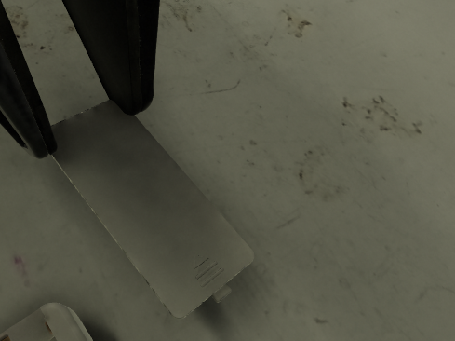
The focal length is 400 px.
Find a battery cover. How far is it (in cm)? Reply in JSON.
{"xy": [187, 230], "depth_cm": 9.8}
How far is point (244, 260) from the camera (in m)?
0.097
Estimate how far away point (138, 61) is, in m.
0.095
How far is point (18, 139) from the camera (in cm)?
9.9
